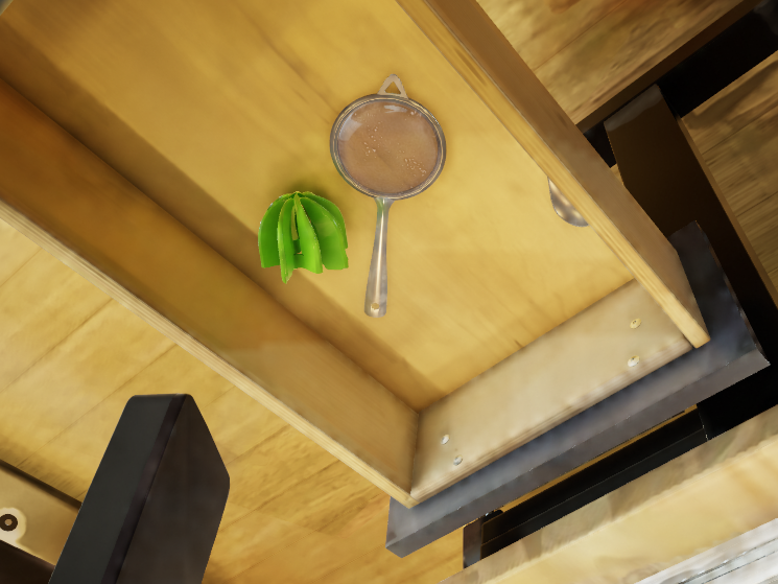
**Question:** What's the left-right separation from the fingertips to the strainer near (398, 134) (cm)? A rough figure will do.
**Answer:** 6 to the left

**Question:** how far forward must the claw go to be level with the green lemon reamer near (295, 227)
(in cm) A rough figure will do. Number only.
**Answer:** 33

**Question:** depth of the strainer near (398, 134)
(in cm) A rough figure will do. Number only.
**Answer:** 48

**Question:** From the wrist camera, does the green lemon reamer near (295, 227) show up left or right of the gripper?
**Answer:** left

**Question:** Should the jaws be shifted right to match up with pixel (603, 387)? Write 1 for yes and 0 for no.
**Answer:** 1

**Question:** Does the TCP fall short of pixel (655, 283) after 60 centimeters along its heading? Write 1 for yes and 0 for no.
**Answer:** 0

